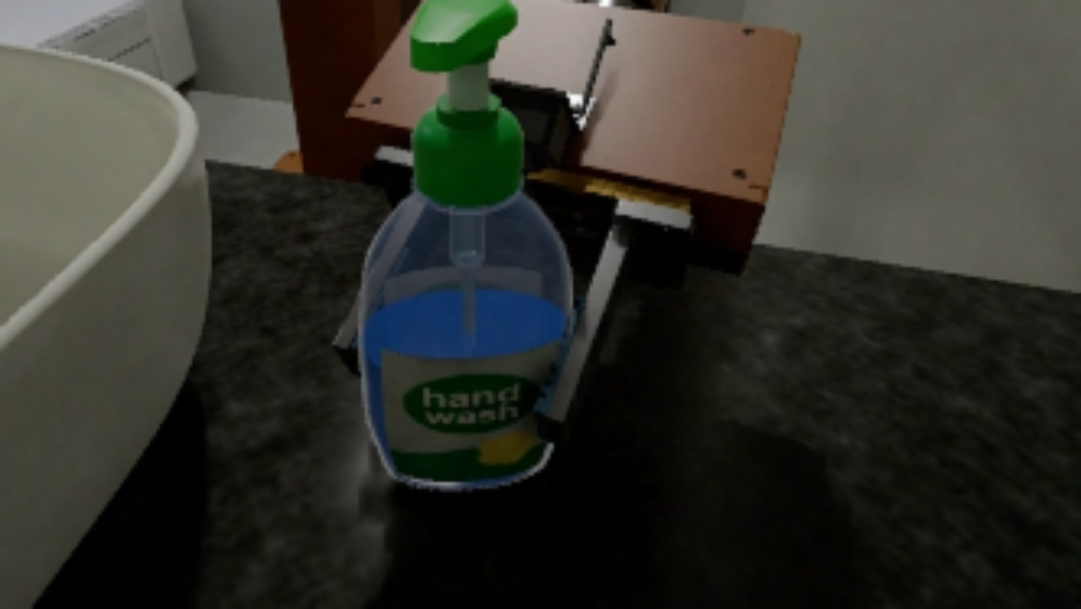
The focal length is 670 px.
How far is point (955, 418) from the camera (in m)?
0.311
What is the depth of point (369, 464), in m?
0.281
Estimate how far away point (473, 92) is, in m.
0.160
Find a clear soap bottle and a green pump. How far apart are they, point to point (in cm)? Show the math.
Clear soap bottle: pixel (444, 301), depth ≈ 18.0 cm
Green pump: pixel (460, 154), depth ≈ 16.0 cm
Difference across the image ≈ 3.8 cm
Depth difference = 18.0 - 16.0 = 2.0 cm
Total distance = sqrt(difference across the image^2 + depth difference^2) = sqrt(3.8^2 + 2.0^2) = 4.3 cm
